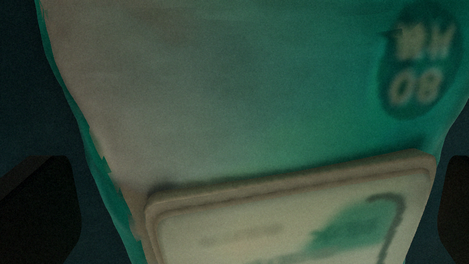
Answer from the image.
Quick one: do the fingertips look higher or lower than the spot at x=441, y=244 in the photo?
higher

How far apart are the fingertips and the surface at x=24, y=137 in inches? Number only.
3.0

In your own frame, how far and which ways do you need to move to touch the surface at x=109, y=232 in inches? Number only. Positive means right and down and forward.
(-2.3, 1.8, 1.8)

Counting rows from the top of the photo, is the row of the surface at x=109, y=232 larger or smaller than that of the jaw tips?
larger

